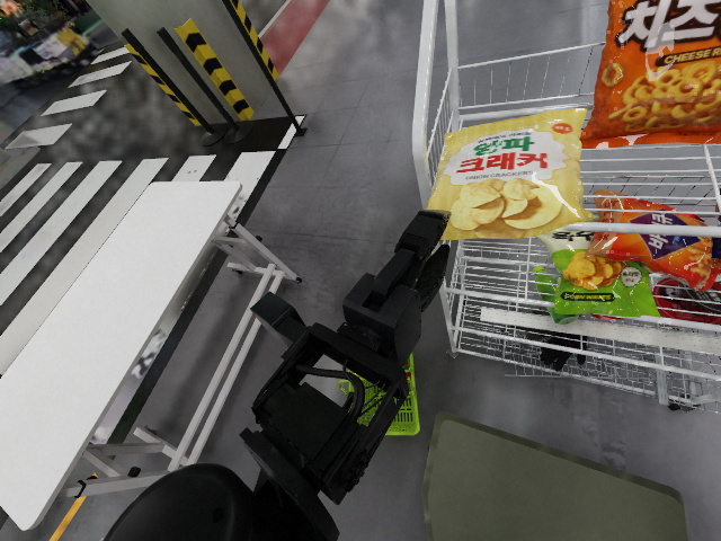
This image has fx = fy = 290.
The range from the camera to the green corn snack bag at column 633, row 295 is 550 millimeters.
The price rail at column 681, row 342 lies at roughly 709 millimeters from the camera.
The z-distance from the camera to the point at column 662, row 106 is 372 millimeters.
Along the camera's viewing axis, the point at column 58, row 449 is 824 millimeters out.
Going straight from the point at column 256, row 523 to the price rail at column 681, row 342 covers 1010 millimeters.
